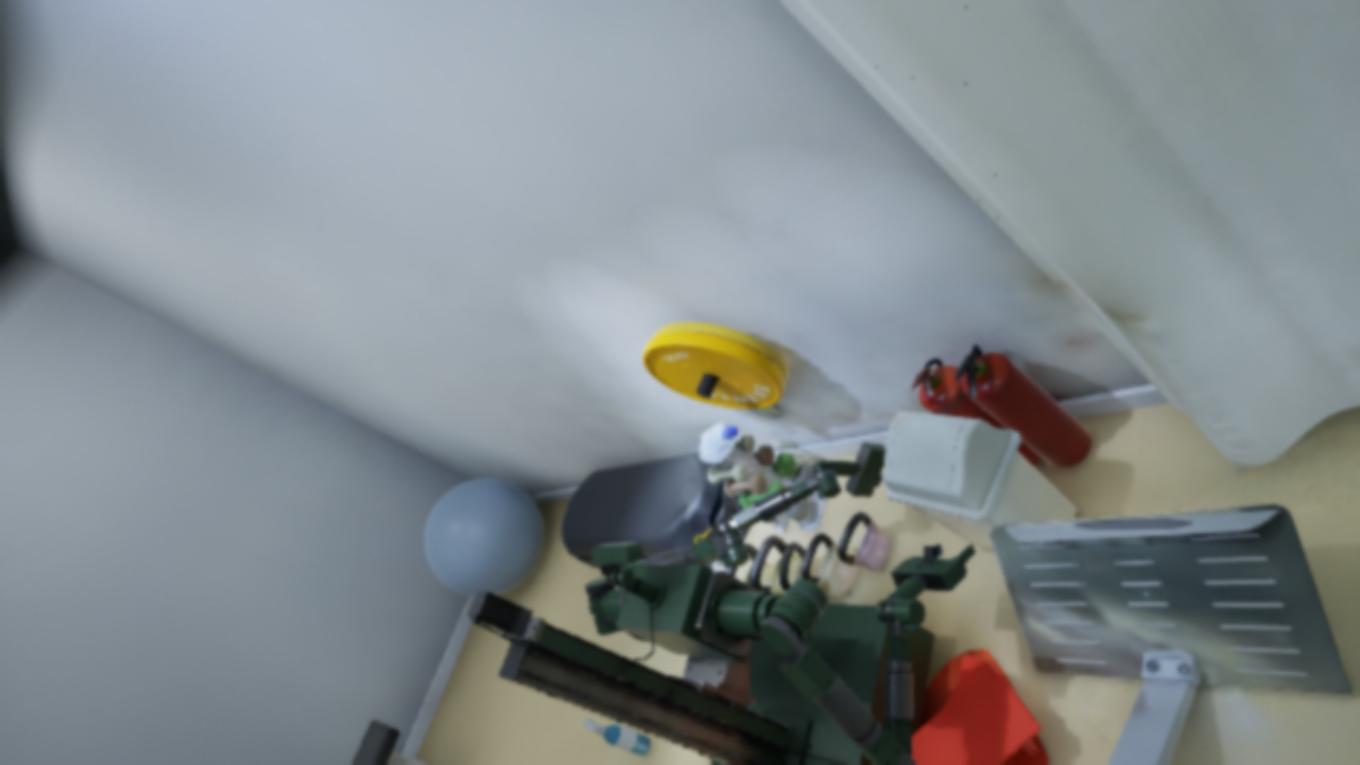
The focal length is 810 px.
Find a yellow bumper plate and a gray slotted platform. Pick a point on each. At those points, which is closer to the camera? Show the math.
Yellow bumper plate: at (691, 355), depth ≈ 233.4 cm
Gray slotted platform: at (1225, 596), depth ≈ 155.9 cm
Comparison: 155.9 < 233.4
Closer to the camera: gray slotted platform
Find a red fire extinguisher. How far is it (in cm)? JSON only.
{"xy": [1067, 440], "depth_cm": 205.5}
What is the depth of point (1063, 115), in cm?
126.6
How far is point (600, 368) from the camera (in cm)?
284.9
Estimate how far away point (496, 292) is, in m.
2.59
